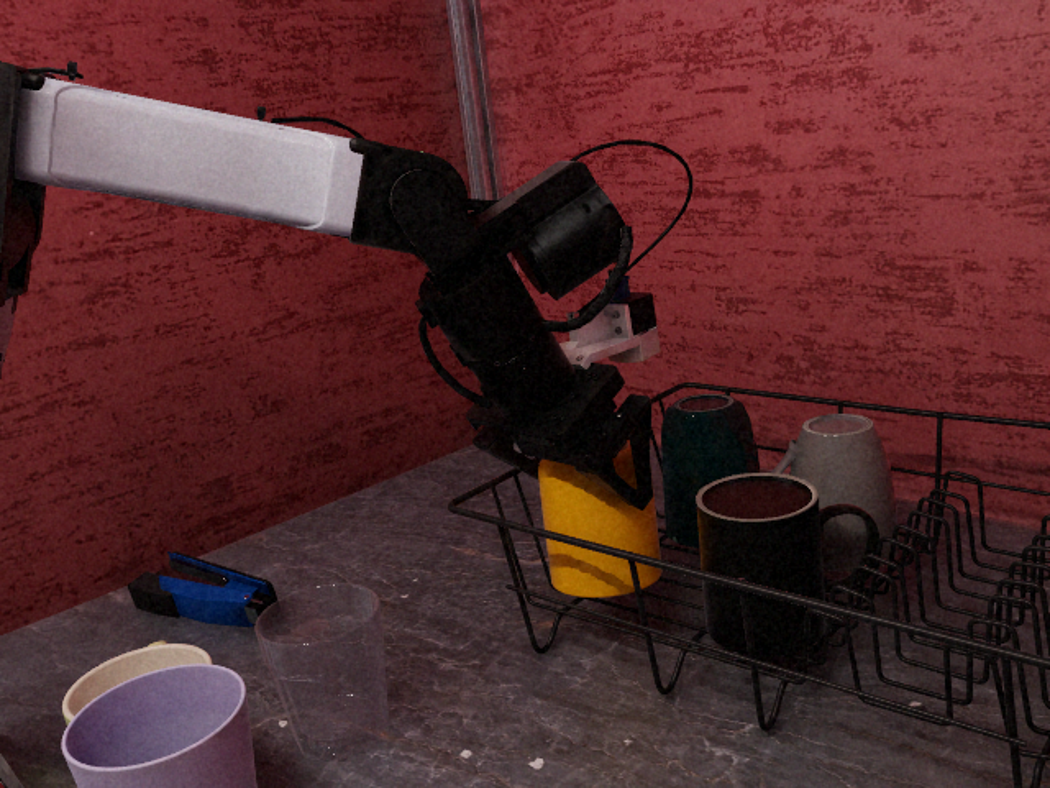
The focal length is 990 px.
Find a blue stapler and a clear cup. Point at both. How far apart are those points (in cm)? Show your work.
Blue stapler: at (159, 593), depth ≈ 86.5 cm
Clear cup: at (335, 723), depth ≈ 63.6 cm
Offset across the image ≈ 20.0 cm
Depth offset = 86.5 - 63.6 = 22.9 cm
Total distance = √(offset across the image² + depth offset²) = √(20.0² + 22.9²) = 30.4 cm
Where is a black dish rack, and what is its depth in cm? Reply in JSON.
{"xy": [985, 649], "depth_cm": 47.7}
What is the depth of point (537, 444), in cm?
64.7
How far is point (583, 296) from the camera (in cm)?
119.6
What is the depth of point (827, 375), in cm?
97.0
